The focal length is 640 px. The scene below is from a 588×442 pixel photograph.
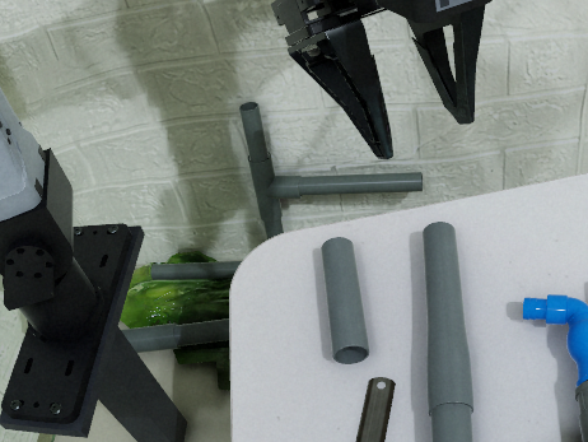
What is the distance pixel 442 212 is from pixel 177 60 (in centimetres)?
33.5

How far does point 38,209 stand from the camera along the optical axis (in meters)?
0.399

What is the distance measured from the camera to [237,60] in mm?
669

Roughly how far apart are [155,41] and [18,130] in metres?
0.300

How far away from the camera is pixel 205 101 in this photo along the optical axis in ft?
2.333

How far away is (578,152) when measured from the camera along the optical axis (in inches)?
27.78

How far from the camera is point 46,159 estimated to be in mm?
435

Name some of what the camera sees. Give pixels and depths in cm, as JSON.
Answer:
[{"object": "grey pipe stand", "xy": [270, 208], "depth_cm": 75.8}]

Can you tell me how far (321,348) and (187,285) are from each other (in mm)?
394

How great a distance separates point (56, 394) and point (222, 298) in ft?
1.169

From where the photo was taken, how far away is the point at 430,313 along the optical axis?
440mm

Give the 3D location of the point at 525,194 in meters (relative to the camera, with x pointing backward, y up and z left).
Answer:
(-0.527, 0.021, -0.199)

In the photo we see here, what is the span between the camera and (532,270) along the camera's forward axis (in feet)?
1.556

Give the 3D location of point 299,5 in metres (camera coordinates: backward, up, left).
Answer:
(-0.305, 0.106, -0.003)

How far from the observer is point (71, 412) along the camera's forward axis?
451 millimetres
